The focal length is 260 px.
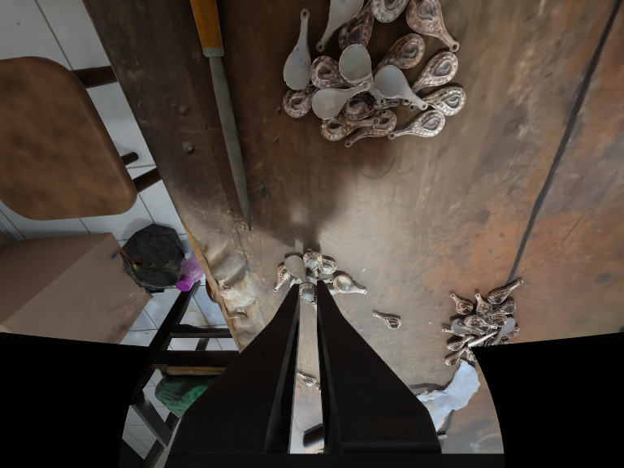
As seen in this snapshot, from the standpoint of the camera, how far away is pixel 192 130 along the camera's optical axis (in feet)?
0.371

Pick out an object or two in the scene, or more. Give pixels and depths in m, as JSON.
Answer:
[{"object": "teardrop", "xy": [421, 127], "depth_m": 0.108}, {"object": "metal file", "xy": [207, 15], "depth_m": 0.086}]

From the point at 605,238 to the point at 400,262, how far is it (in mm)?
107

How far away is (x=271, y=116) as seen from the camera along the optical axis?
0.358ft

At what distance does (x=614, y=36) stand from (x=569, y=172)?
0.051 meters

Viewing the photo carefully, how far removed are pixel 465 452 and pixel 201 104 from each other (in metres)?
0.432

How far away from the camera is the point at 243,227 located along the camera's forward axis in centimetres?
14.0

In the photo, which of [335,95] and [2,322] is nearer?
[335,95]

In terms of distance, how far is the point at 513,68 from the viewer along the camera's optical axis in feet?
0.324

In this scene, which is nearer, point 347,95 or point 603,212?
point 347,95

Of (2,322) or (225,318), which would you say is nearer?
(225,318)

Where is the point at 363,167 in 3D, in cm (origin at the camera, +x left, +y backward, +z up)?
(-2.4, -12.1, 3.0)

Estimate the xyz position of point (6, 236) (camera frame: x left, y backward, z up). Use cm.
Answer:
(132.4, -113.9, -0.9)

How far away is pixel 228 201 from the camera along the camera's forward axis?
131mm

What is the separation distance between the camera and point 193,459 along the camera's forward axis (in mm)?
50

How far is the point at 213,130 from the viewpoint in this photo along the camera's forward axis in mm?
113

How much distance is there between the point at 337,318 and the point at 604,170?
0.461 feet

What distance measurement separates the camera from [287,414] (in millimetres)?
99
